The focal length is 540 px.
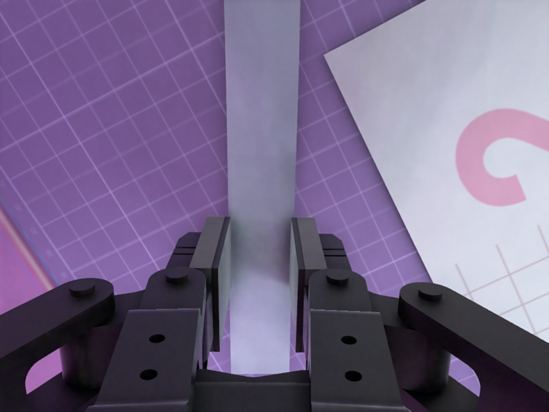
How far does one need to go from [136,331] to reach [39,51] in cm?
12.9

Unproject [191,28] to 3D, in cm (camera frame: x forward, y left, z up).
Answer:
(17.7, 2.7, 5.8)

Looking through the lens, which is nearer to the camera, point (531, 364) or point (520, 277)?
point (531, 364)

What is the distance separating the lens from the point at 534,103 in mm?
182

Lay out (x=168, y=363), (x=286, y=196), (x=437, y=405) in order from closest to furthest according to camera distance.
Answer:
1. (x=168, y=363)
2. (x=437, y=405)
3. (x=286, y=196)

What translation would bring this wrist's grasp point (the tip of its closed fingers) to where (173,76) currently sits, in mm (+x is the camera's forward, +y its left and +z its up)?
(28, 30, 58)

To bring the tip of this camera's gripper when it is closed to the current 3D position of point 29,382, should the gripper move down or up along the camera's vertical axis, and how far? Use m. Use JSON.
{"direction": "down", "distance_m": 0.041}

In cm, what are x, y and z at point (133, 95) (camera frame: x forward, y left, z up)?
(18.3, 4.8, 3.8)

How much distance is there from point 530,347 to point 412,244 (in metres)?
0.11

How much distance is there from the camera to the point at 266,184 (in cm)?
15.1

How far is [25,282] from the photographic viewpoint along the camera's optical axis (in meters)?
0.19

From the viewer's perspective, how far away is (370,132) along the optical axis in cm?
18.5

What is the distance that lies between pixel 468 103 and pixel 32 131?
0.489 ft

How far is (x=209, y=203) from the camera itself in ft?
0.64

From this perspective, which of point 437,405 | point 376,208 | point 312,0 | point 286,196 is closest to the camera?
point 437,405

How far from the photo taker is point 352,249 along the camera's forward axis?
20.0 cm

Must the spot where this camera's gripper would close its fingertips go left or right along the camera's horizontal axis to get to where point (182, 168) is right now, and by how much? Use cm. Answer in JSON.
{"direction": "left", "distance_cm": 2.9}

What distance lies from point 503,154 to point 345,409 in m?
0.15

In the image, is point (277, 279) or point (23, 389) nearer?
point (23, 389)

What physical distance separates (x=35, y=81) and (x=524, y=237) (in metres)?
0.18

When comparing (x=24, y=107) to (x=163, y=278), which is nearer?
(x=163, y=278)

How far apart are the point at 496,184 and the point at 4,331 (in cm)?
16.0

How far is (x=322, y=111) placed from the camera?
0.18 metres

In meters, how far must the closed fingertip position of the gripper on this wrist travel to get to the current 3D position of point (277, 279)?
0.01

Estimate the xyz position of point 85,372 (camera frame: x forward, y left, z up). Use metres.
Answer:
(0.108, 0.038, -0.033)

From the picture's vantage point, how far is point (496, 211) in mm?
193

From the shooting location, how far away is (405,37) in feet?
0.58
